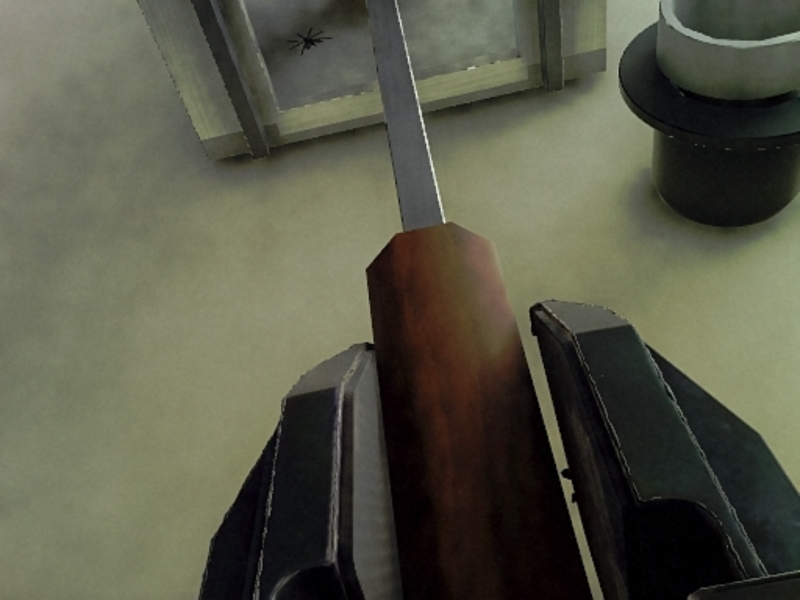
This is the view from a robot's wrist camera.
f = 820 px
Horizontally, the black container located at (725, 175) is offset from the gripper to the right.
Looking down the gripper's axis, the fingertips are behind the black container located at (725, 175) by 63 mm.
